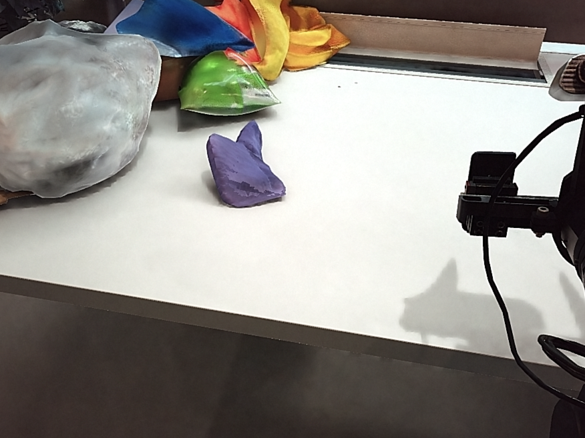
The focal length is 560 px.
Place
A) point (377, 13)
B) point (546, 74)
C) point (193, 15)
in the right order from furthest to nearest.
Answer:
1. point (377, 13)
2. point (546, 74)
3. point (193, 15)

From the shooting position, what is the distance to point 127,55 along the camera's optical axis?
59.1cm

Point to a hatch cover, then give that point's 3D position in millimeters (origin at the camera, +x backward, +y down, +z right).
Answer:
(463, 47), at (-946, -293, 290)

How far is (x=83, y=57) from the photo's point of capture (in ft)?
1.81

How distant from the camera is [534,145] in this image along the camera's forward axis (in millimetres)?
345

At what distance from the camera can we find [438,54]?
95.9 cm

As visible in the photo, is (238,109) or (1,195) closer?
(1,195)

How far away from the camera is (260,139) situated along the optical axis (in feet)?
2.21

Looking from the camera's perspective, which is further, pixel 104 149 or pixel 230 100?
pixel 230 100

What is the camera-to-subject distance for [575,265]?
319mm

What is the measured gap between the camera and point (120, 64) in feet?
1.91

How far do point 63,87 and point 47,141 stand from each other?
2.16 inches

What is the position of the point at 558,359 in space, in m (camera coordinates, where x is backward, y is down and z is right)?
(-0.230, 0.057, 0.108)

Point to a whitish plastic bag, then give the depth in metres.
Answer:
[17,93], 0.514 metres

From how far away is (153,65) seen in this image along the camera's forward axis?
0.62m

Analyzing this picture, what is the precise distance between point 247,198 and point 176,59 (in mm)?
287

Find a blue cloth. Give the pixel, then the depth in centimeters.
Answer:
(159,19), 75.1 centimeters

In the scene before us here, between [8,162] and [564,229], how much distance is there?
0.49m

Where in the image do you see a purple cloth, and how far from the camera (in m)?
(241, 160), 0.603 m

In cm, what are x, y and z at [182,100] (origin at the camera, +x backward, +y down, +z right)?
(-70.5, -15.2, -14.1)

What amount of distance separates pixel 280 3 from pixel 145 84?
401mm

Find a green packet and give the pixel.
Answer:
[212,82]
